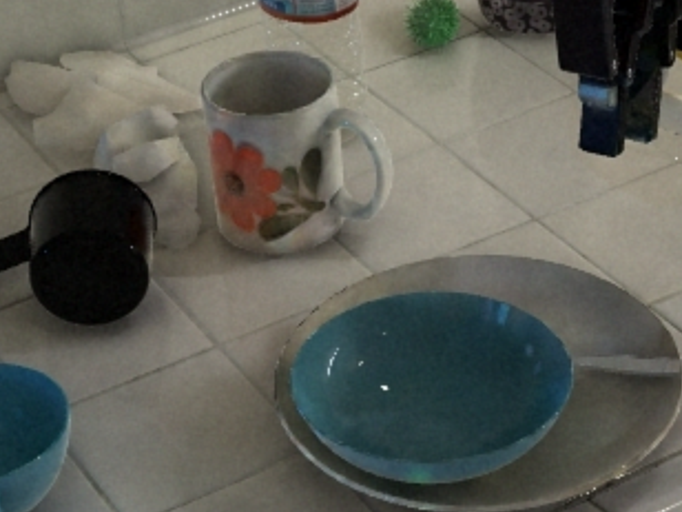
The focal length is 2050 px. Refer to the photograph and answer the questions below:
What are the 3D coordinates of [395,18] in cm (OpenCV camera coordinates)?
(4.0, -17.4, 150.6)

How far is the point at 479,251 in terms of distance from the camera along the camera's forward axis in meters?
1.25

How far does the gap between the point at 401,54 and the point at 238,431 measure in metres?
0.42

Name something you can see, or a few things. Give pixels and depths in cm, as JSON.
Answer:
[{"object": "white flowered mug", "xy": [266, 205], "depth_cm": 124.0}, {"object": "blue bowl", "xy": [463, 388], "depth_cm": 111.1}, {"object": "small black pot", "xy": [78, 233], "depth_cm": 117.1}, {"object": "crumpled white sheet", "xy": [162, 169], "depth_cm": 131.7}]

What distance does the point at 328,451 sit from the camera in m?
1.08

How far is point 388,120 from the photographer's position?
54.58 inches

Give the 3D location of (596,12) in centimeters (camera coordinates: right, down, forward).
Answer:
(12.1, -11.5, 97.2)

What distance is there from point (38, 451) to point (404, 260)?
0.890 ft

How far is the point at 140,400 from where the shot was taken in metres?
1.15

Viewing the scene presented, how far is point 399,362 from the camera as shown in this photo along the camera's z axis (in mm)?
1121

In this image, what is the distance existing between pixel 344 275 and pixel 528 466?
217 mm

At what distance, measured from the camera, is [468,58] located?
4.754ft

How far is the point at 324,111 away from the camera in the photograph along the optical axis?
1222mm

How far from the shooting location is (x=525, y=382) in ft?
3.60
